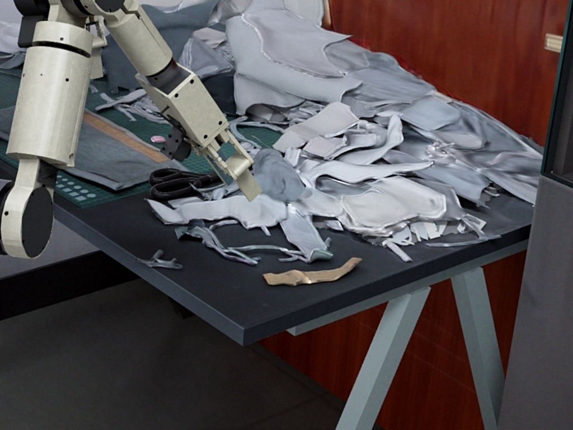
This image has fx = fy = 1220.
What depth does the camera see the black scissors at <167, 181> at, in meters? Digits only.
1.83

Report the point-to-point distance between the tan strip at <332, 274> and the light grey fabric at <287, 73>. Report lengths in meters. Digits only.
0.65

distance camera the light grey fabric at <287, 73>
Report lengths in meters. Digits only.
2.17

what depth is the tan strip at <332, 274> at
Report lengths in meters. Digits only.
1.61

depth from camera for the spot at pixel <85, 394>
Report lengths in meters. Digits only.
2.69

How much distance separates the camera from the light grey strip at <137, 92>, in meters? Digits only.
2.18

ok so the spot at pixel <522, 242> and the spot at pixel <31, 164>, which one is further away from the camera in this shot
spot at pixel <522, 242>

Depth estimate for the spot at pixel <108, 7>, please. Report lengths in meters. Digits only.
1.26

